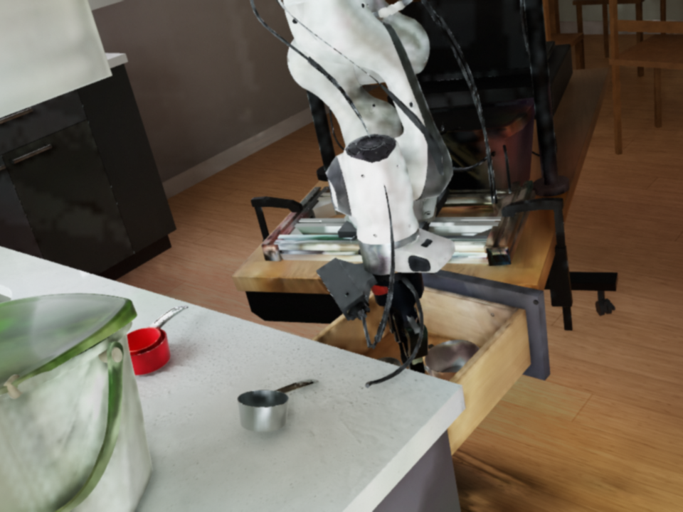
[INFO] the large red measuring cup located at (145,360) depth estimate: 1.1 meters.
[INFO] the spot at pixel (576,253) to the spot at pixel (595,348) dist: 0.6 meters.
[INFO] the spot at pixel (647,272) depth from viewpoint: 2.8 meters.
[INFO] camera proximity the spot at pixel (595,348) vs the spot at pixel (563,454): The spot at pixel (563,454).
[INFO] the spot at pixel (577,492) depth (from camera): 2.0 meters.
